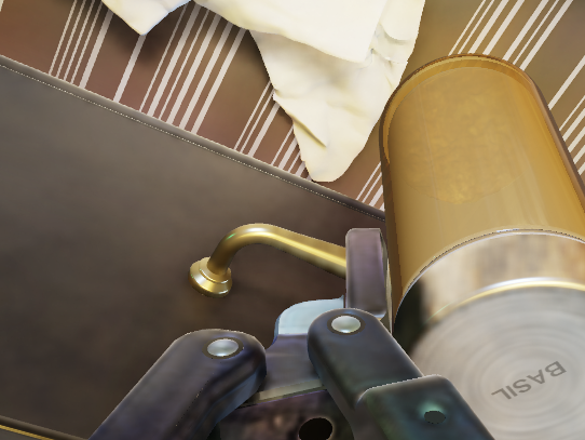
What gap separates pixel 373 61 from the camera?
529mm

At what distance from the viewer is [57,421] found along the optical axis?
22.6cm

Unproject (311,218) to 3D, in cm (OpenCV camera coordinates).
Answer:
(0.8, -0.1, 35.9)

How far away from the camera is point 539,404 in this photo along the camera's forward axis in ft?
0.458

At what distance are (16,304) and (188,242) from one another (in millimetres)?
75

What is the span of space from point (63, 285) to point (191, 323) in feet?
0.144

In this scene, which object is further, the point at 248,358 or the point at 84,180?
the point at 84,180

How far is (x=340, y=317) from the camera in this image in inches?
4.83

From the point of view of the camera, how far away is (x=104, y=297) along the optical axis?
0.268 m

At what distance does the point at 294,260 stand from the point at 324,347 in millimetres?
214

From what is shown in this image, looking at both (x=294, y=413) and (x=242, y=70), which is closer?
(x=294, y=413)

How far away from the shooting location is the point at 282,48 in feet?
1.704

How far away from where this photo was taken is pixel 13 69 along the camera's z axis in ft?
1.126

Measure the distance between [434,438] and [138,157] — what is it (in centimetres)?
26.3

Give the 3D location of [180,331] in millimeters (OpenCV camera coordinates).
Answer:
(-37, 37, 272)

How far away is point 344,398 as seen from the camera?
107 mm

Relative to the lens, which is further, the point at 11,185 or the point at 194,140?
the point at 194,140
